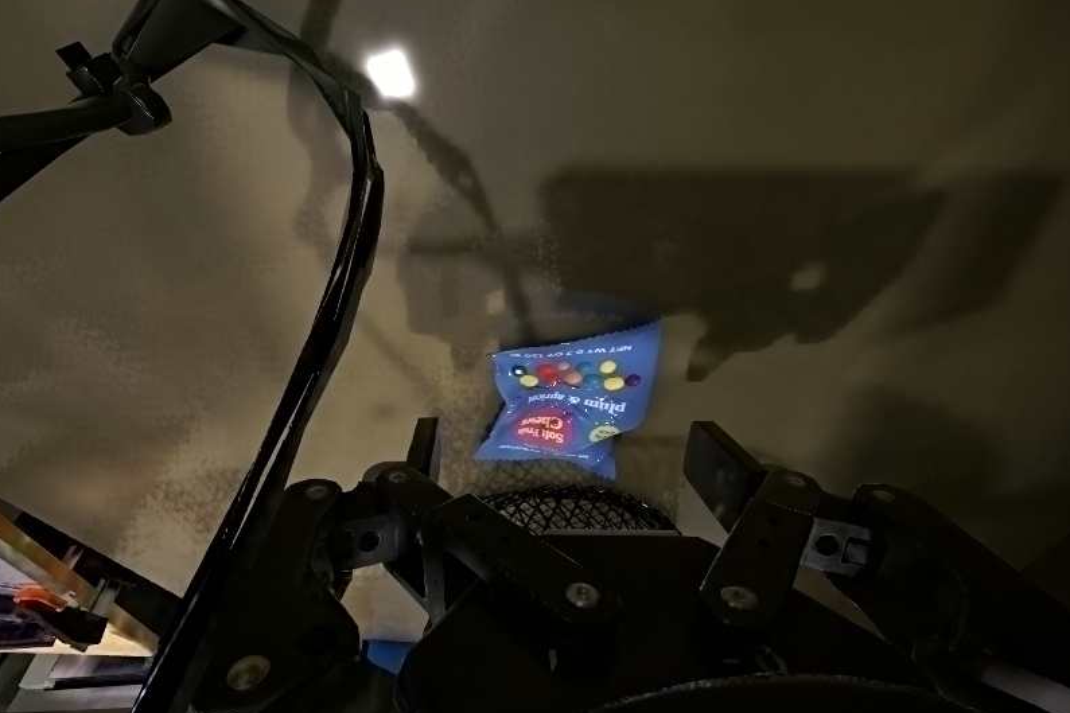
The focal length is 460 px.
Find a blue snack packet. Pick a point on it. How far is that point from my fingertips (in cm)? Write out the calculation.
Where the fingertips would meet: at (558, 427), depth ≈ 17.3 cm
Blue snack packet: at (569, 392), depth ≈ 18.3 cm
Forward = object depth − fingertip depth = 18.3 − 17.3 = 1.0 cm
Right of the fingertips ≈ 0.7 cm
Down from the fingertips ≈ -1.4 cm
Distance = √(forward² + right² + down²) = √(1.0² + 0.7² + (-1.4)²) = 1.9 cm
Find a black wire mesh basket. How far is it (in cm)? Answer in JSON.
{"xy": [518, 497], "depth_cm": 25.3}
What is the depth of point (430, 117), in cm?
12.4
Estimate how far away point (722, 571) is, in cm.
8.0
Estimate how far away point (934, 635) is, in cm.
8.6
